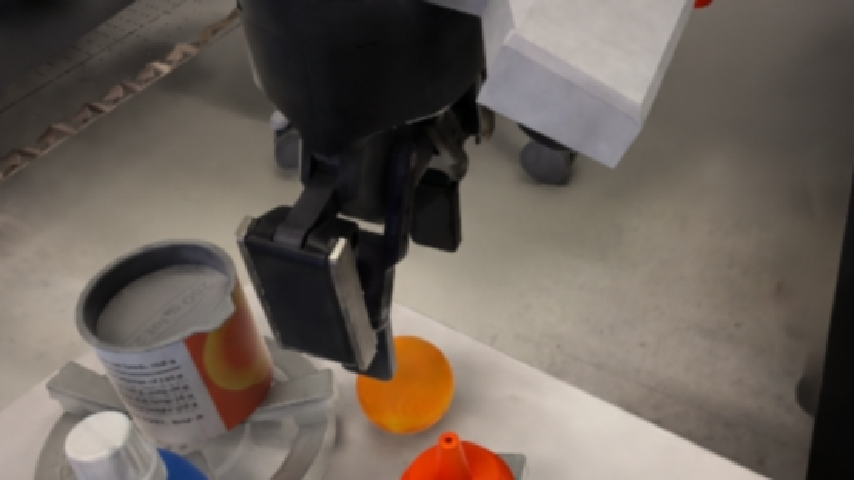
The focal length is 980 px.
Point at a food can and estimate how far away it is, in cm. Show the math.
Pixel: (171, 388)
Edge pixels: (123, 402), (264, 341)
Size in the image = √((264 - 123)² + (402 - 341)²) = 154 px
Actual size ≈ 6.2 cm
Distance = focal length · actual size / size in the image = 980 · 6.2 / 154 = 39.5 cm
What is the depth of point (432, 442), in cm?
42.9
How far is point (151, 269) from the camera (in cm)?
42.4
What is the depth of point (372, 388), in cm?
41.3
